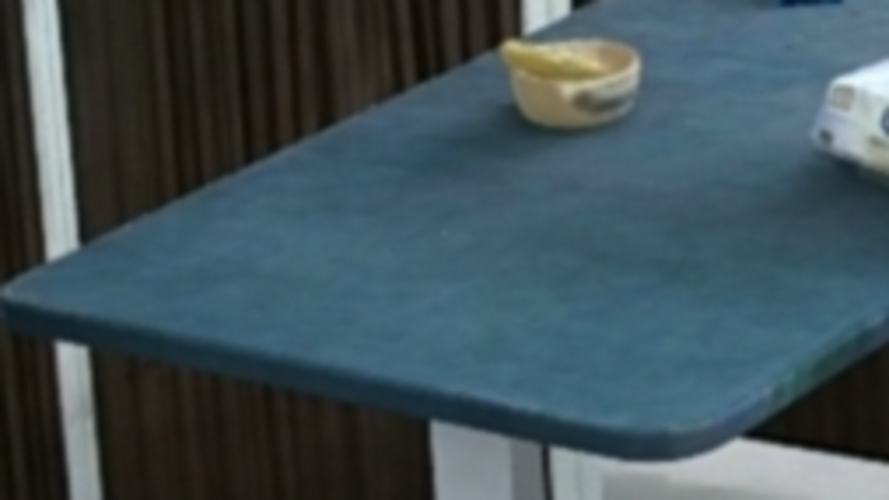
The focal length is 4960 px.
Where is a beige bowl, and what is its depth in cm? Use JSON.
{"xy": [537, 92], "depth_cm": 446.5}
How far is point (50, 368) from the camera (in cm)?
463.1
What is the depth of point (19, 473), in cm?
460.8
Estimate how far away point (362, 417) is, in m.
4.907
